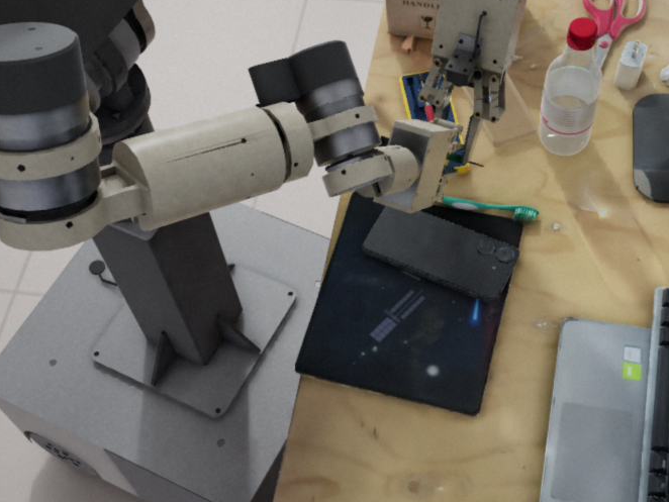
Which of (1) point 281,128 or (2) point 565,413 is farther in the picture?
(2) point 565,413

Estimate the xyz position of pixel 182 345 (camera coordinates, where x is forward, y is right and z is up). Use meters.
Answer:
(1.612, -0.240, -0.151)

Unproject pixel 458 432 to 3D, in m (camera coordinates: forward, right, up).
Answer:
(1.077, 0.133, -0.195)

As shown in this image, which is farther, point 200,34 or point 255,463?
point 200,34

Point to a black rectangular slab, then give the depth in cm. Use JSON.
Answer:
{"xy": [420, 252], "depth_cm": 118.9}

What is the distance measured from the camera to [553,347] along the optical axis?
3.676 ft

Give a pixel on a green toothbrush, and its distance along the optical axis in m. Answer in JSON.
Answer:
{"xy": [526, 215], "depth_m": 1.203}

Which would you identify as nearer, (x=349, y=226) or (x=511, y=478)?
(x=511, y=478)

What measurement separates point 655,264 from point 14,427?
130.5 centimetres

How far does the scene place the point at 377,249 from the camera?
1.196 meters

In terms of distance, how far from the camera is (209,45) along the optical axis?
246.0 centimetres

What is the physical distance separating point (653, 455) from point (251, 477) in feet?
2.358

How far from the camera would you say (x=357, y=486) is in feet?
3.461

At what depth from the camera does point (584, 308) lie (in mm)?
1144

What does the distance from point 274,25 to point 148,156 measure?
70.99 inches

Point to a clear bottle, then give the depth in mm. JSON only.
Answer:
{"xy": [574, 125], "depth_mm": 1203}

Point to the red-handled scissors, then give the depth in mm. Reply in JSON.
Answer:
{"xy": [606, 18], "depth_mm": 1368}

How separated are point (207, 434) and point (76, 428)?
0.693ft

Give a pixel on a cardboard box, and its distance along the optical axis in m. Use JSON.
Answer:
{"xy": [414, 8], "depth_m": 1.352}

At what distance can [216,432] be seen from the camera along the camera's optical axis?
1.588 m

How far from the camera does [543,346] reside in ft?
3.682

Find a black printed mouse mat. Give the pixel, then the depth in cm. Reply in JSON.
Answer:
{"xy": [394, 343], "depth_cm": 113.7}

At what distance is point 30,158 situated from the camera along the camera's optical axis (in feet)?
2.183
